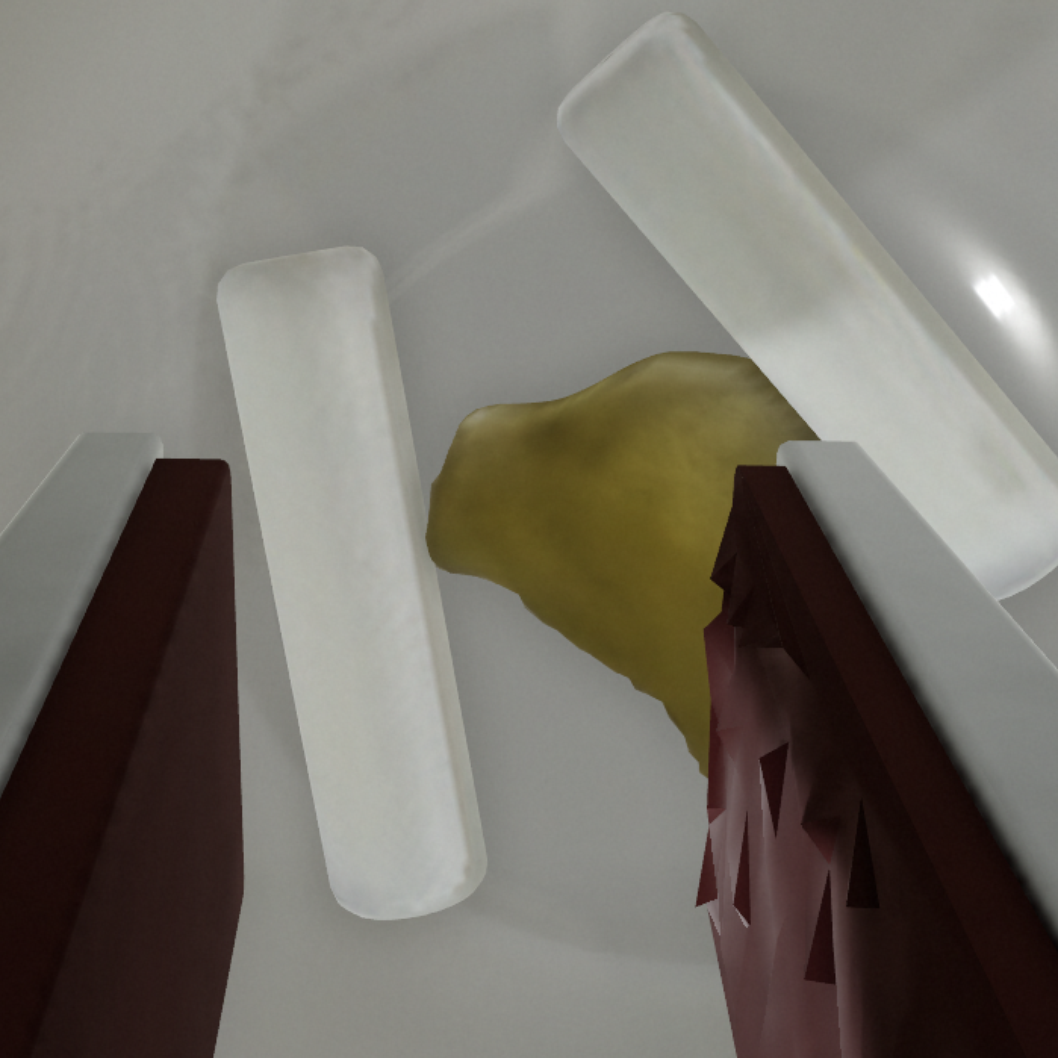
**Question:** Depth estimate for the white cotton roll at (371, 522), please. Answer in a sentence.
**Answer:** The white cotton roll at (371, 522) sits about 104 mm away.

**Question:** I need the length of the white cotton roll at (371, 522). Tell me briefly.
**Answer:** Around 39 mm long.

